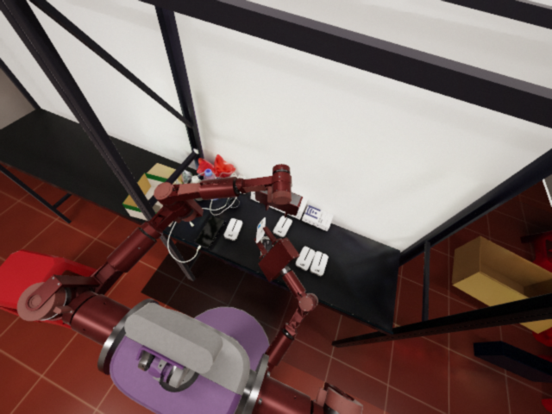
line length the dark rectangular block seen at <497, 351> to the white pocket router seen at <282, 225> = 1.74m.
camera depth of pixel <81, 117> = 0.60m.
depth of the dark rectangular block seen at <497, 351> = 1.57m.
farther of the white pocket router seen at <282, 225> and pixel <90, 412> = Pixel <90, 412>.
